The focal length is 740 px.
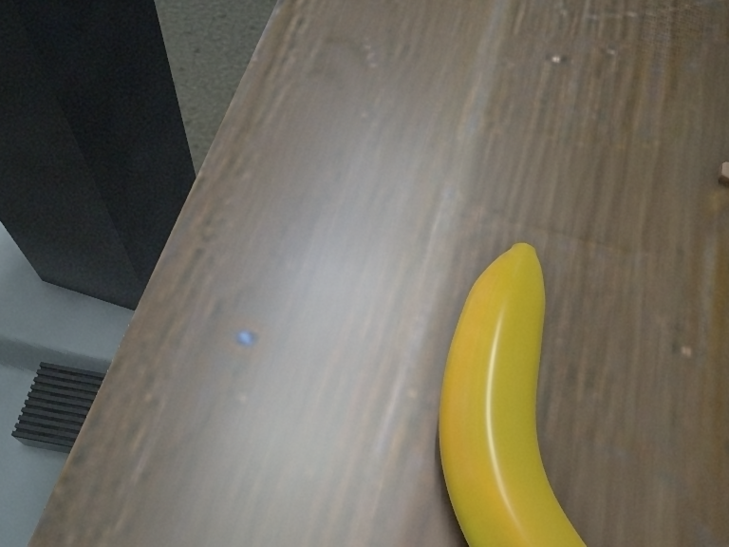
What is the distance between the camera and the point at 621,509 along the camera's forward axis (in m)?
0.28

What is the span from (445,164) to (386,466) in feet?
0.47

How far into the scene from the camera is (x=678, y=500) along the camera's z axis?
28.2 centimetres

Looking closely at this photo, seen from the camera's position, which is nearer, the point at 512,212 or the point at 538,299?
the point at 538,299

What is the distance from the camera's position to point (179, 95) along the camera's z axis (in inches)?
56.85

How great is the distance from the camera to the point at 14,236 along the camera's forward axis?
76.5 cm

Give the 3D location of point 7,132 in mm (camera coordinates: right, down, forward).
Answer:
(-277, -109, 581)

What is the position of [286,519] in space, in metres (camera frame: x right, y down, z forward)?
(-0.028, 0.089, 0.270)

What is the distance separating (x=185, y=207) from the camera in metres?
0.33

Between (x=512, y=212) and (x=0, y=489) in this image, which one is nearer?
(x=512, y=212)

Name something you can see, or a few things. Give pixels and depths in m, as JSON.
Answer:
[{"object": "yellow banana", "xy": [480, 389], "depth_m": 0.262}]

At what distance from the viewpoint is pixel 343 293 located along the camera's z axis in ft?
1.03

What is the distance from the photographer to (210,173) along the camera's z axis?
338 millimetres

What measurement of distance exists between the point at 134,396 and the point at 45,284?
2.065 feet

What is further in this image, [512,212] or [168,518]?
[512,212]

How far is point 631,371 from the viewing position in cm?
30.6

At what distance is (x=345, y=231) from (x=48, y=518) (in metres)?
0.16
